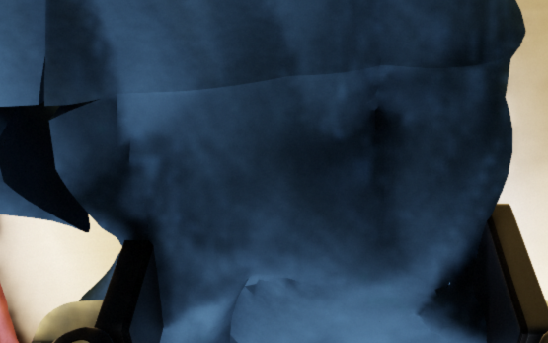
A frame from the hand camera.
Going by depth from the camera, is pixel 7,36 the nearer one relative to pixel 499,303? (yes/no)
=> yes
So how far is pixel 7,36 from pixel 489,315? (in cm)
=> ~11.0 centimeters
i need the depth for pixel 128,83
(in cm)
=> I'd say 10.7 centimeters.
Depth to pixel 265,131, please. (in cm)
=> It's about 11.0 centimeters away.
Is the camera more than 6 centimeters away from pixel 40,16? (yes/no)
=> yes
